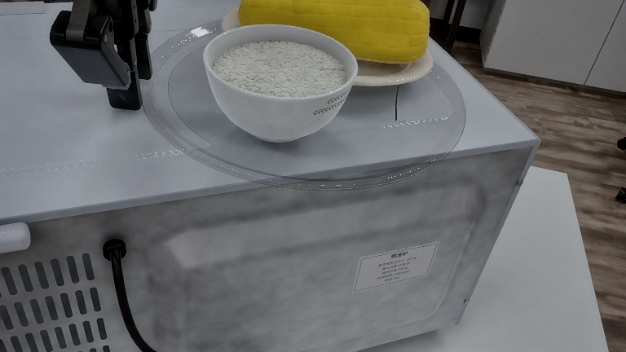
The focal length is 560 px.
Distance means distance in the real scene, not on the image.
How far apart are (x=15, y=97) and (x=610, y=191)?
7.091ft

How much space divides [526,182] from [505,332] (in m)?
0.286

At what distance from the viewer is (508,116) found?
453mm

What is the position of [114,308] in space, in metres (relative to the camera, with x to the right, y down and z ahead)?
(-0.138, 0.092, 0.389)

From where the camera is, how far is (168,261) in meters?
0.366

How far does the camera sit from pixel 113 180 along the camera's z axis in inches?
13.56

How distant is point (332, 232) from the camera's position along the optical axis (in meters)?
0.399

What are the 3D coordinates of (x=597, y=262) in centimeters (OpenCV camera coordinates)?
(91.0, 27.8, 179.6)

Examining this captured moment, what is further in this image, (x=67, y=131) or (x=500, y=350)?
(x=500, y=350)

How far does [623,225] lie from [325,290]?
1862 mm

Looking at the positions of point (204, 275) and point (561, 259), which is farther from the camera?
point (561, 259)

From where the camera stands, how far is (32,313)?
0.365 metres

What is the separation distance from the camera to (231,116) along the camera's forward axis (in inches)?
13.85

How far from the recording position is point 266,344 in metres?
0.453

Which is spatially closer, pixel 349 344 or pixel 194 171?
pixel 194 171

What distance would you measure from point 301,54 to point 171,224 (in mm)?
143

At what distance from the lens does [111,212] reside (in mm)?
335
